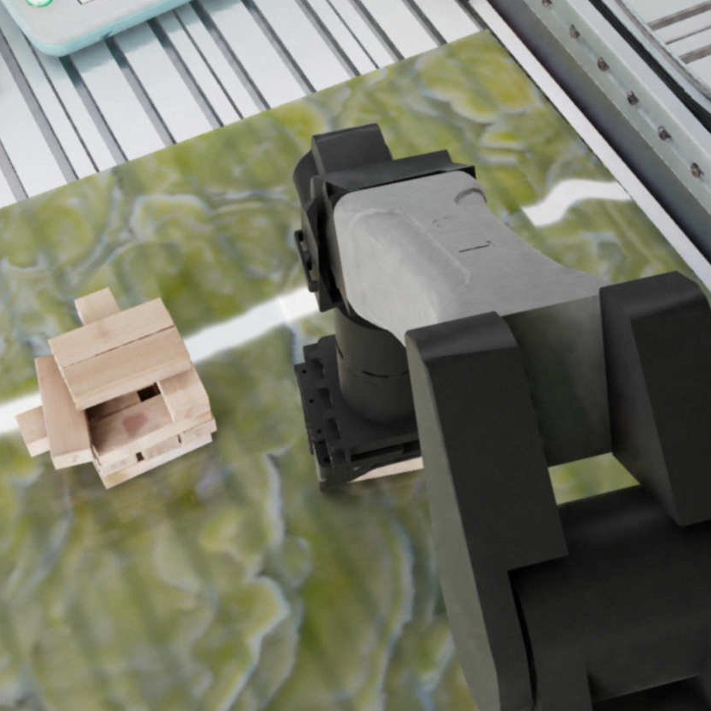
Which one is farther, camera-wise: the point at 486,605 or the wooden block at 178,395? the wooden block at 178,395
Depth to the point at 304,183, please. 69.5 cm
quick q: the point at 182,525 under 51 cm from the cam? (yes/no) no
What distance is the point at 448,567 from the camera at? 40.8 cm
Camera-wise, the point at 488,231 or the point at 255,363, which is closer? the point at 488,231
What's the length of the vector from the point at 269,396 to the wooden block at 178,395? 8.7 cm
